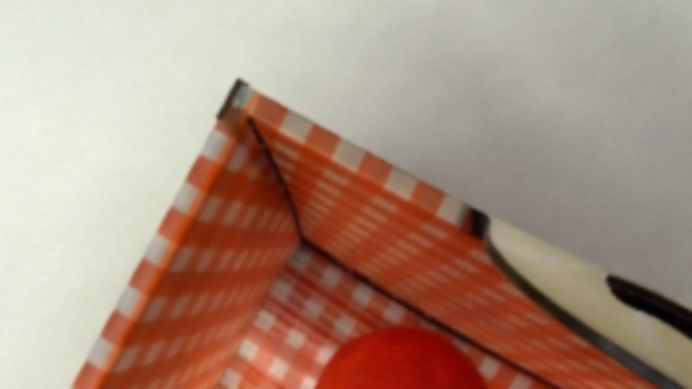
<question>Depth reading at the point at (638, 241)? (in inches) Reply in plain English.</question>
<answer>Close to 9.3 inches.</answer>
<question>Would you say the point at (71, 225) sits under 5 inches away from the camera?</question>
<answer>No</answer>
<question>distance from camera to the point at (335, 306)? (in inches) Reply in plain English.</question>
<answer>Roughly 8.9 inches.</answer>
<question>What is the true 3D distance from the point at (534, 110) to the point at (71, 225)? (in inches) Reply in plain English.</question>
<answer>Roughly 5.7 inches in a straight line.</answer>
